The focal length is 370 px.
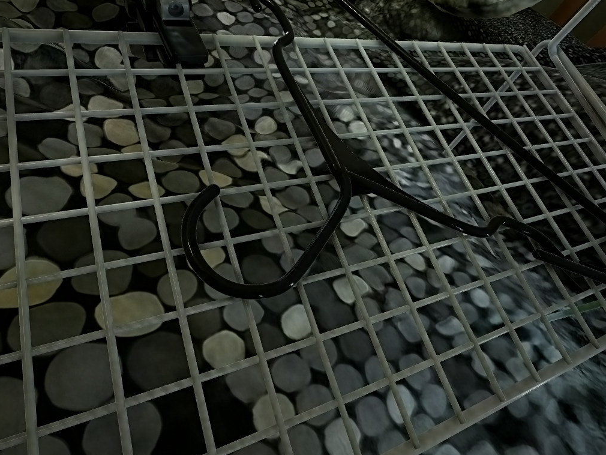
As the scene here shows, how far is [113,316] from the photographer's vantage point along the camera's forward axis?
268mm

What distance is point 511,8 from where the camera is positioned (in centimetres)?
52.3

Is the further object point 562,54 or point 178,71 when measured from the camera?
point 562,54

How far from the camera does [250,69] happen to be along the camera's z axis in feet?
0.75

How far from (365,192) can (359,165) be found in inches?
0.72

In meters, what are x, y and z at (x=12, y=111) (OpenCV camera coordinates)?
(-0.133, -0.053, 0.170)

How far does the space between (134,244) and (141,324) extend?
0.584 feet

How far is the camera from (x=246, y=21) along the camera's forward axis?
1.532 feet

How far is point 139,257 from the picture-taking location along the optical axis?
0.518 feet

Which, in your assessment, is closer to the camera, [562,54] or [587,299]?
[562,54]

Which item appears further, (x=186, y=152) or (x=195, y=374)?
(x=186, y=152)

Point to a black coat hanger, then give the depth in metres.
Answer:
[335, 150], 0.213 metres

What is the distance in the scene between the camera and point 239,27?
1.508ft

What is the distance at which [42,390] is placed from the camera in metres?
0.23

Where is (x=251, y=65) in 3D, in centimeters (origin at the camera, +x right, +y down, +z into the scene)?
(-6.2, -19.2, 44.0)

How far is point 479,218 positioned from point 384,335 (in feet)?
0.78

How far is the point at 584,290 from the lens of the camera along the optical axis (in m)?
0.42

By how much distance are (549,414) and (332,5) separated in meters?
0.59

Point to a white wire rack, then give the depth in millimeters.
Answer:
(582, 356), 208 millimeters
